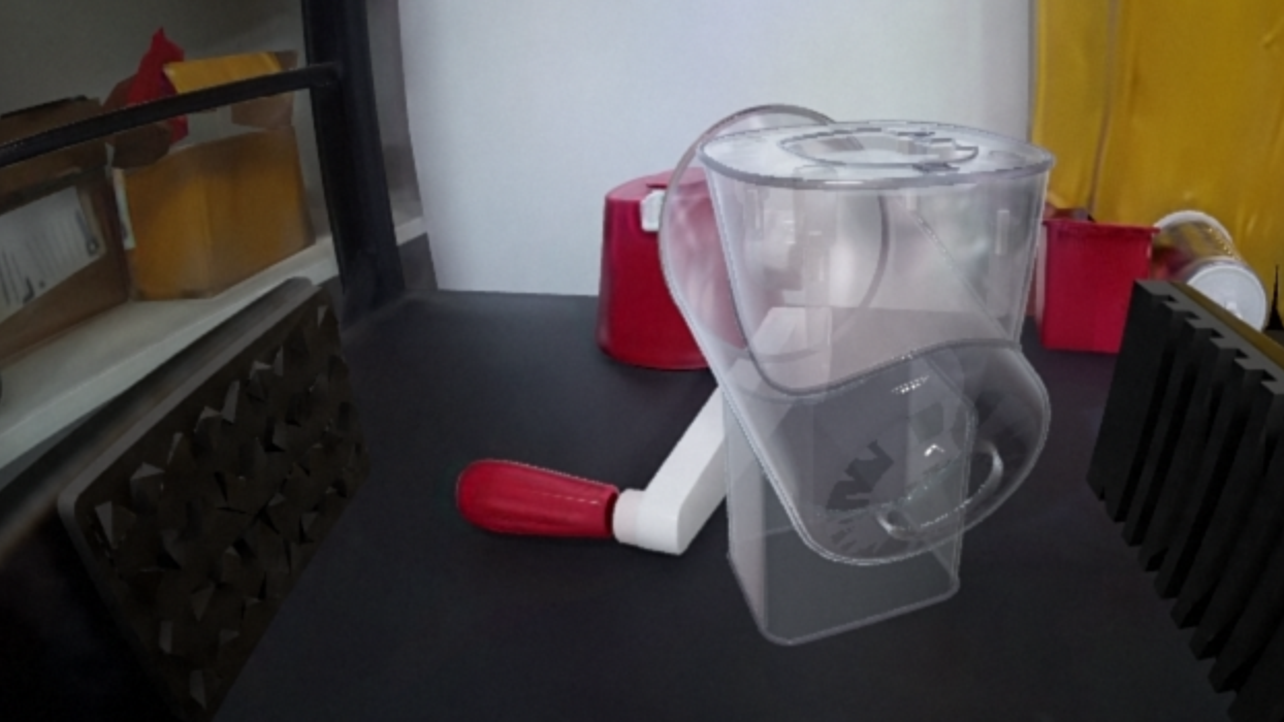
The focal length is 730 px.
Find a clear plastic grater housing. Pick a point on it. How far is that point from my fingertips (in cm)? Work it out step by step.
Where the fingertips would meet: at (737, 388), depth ≈ 7.0 cm
Clear plastic grater housing: at (878, 318), depth ≈ 14.2 cm
Forward = object depth − fingertip depth = 14.2 − 7.0 = 7.2 cm
Right of the fingertips ≈ 2.7 cm
Down from the fingertips ≈ -0.8 cm
Distance = √(forward² + right² + down²) = √(7.2² + 2.7² + (-0.8)²) = 7.7 cm
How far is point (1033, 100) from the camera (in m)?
0.466
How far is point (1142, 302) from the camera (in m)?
0.064
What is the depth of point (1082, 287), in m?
0.367
